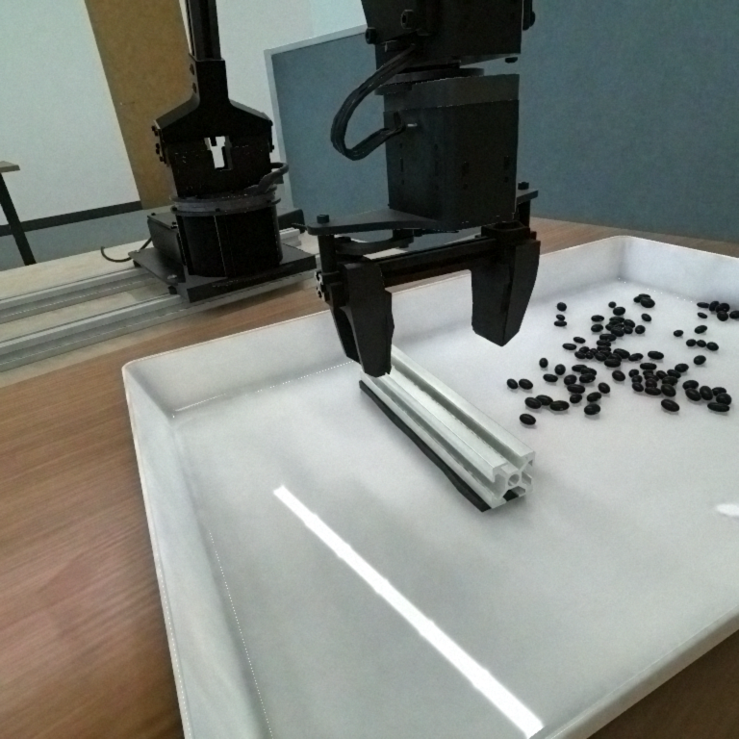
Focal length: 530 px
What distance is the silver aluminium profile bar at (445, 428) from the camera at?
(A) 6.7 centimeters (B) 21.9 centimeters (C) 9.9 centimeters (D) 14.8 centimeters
B
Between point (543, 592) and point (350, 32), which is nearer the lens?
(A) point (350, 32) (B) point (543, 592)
B
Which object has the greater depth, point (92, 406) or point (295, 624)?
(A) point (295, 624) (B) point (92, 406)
B
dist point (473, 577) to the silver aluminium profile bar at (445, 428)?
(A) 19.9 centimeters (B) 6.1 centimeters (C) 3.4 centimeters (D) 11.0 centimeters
B
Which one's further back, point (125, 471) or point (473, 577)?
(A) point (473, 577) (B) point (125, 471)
B
